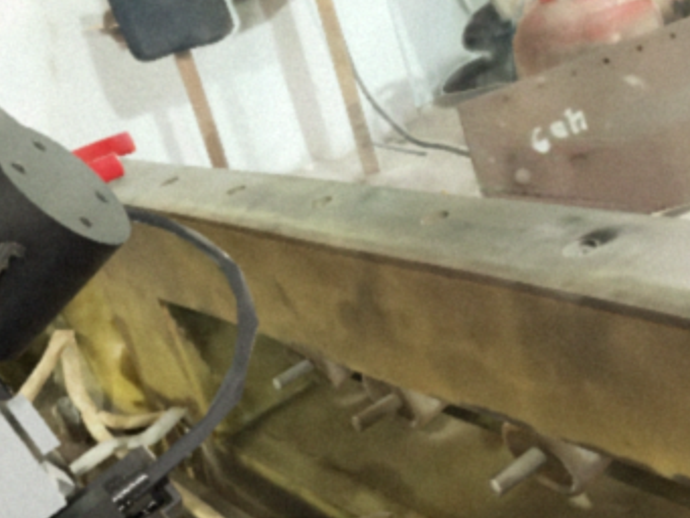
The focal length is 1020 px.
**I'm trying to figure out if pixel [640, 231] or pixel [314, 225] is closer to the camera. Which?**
pixel [640, 231]

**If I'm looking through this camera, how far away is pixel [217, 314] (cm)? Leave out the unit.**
54.3

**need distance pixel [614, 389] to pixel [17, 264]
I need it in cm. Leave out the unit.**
18.8

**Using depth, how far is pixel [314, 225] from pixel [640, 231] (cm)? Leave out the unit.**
15.3

